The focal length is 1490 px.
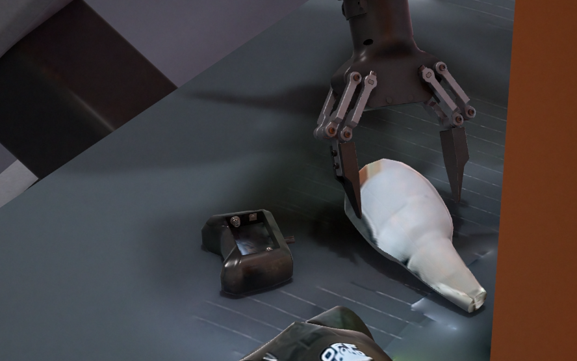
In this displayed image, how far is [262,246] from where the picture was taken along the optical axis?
46.90 inches

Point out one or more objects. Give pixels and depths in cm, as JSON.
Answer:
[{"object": "dark hollow casing", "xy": [235, 240], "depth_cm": 119.8}]

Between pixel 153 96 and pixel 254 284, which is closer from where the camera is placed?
pixel 254 284

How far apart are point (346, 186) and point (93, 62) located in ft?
1.518

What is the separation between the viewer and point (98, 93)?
152.1cm

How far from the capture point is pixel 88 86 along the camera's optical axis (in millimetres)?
1519

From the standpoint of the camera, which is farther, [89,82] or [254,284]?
[89,82]

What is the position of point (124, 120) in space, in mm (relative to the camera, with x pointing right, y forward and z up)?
(-167, 1520, 61)

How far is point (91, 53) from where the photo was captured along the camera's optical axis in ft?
5.083

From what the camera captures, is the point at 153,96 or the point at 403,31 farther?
the point at 153,96

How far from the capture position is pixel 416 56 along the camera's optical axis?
1.189m

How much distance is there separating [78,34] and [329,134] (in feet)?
1.593

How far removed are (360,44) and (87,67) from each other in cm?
44.3

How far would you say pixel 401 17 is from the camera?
117.3 cm

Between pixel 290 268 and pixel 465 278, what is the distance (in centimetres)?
13.8

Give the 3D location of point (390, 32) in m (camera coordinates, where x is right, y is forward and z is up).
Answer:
(0.080, 1.168, 0.115)

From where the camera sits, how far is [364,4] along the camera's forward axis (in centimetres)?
116.9

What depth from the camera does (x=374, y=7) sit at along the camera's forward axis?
3.834 ft
